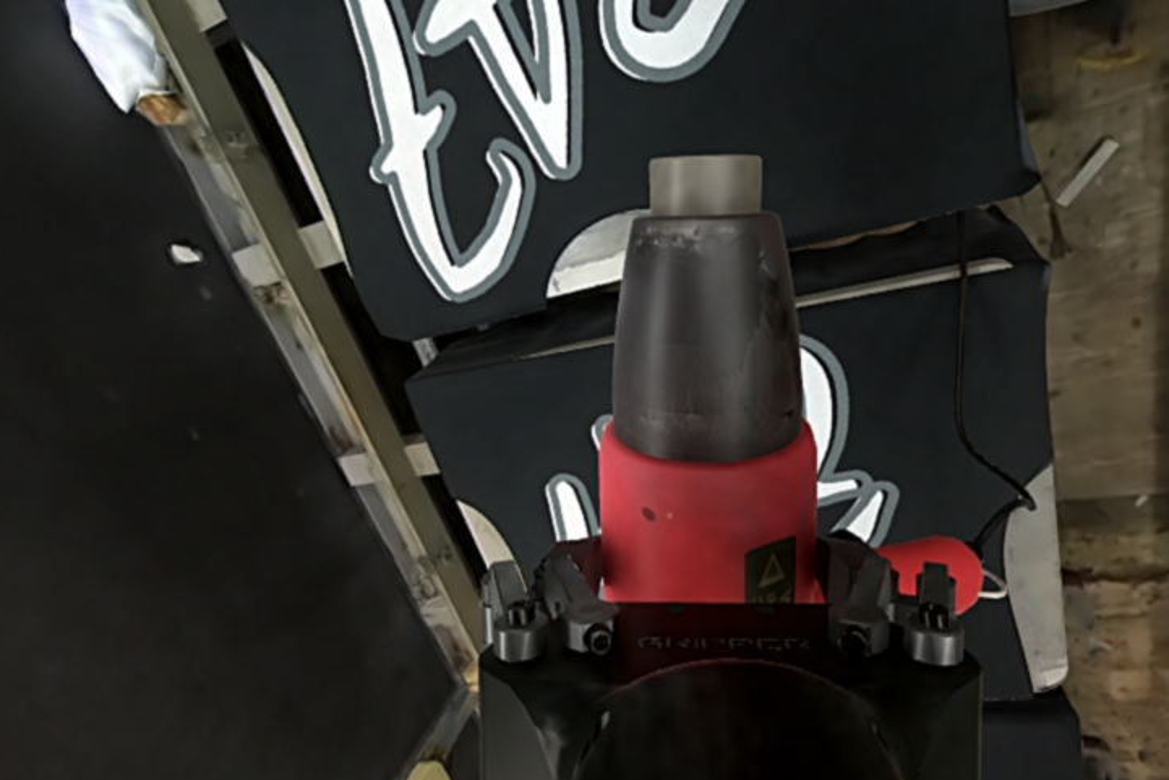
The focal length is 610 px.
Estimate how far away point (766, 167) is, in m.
0.44
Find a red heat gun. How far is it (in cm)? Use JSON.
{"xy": [709, 266], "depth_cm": 15.9}
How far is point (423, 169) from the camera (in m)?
0.51
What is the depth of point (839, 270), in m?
0.53
